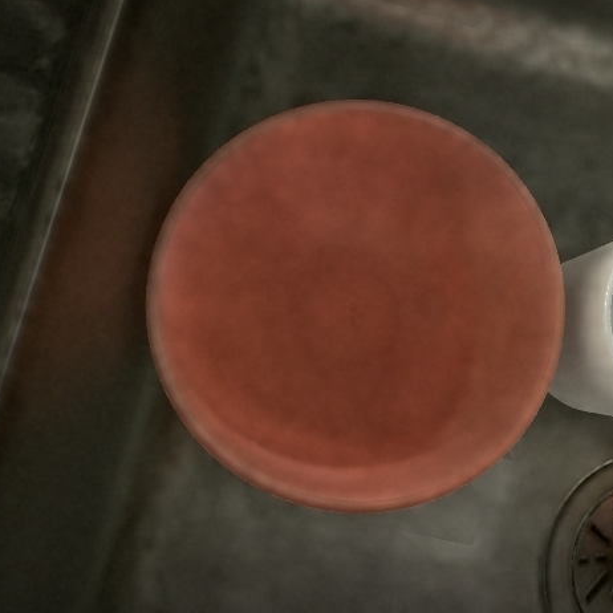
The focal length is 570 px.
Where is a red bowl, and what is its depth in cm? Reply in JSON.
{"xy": [376, 316], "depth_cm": 27.2}
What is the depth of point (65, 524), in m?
0.178
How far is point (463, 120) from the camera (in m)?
0.295
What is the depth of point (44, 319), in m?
0.138
